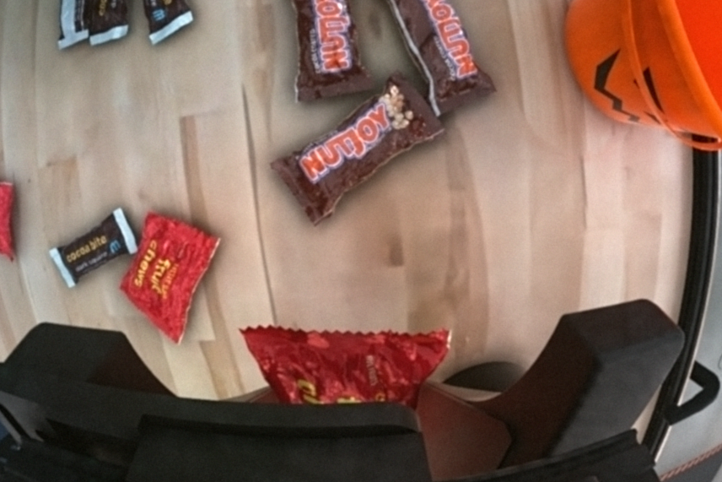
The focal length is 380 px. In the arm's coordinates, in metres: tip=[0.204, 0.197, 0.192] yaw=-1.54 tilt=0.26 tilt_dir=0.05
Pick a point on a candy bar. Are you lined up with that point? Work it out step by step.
Candy bar: pixel (69, 13)
Spot straight below the gripper: (345, 303)
Offset right in the image ~ -0.193 m
Offset up in the image ~ 0.217 m
Image right, in the arm's axes = (cos(yaw), sin(yaw)) = (cos(-1.54), sin(-1.54)) = (0.031, -1.000)
Image up, in the arm's axes = (-sin(yaw), cos(yaw)) = (1.000, 0.031)
Move = offset right * image right + offset up * image up = -0.193 * (0.031, -1.000) + 0.217 * (1.000, 0.031) = (0.211, 0.200) m
New position = tip + move = (0.204, 0.197) + (0.211, 0.200) = (0.415, 0.397) m
Length of the move = sqrt(0.211**2 + 0.200**2) = 0.291 m
Lined up (within 0.02 m)? 0.291 >= 0.02, so no
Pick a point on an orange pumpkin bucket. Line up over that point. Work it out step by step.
Orange pumpkin bucket: pixel (649, 32)
Spot straight below the gripper: (345, 303)
Offset right in the image ~ 0.152 m
Offset up in the image ~ 0.155 m
Image right, in the arm's axes = (cos(yaw), sin(yaw)) = (cos(-1.54), sin(-1.54)) = (0.031, -1.000)
Image up, in the arm's axes = (-sin(yaw), cos(yaw)) = (1.000, 0.031)
Move = offset right * image right + offset up * image up = 0.152 * (0.031, -1.000) + 0.155 * (1.000, 0.031) = (0.160, -0.147) m
New position = tip + move = (0.204, 0.197) + (0.160, -0.147) = (0.364, 0.050) m
Length of the move = sqrt(0.160**2 + (-0.147)**2) = 0.217 m
Already lined up (within 0.02 m)? 0.217 >= 0.02, so no
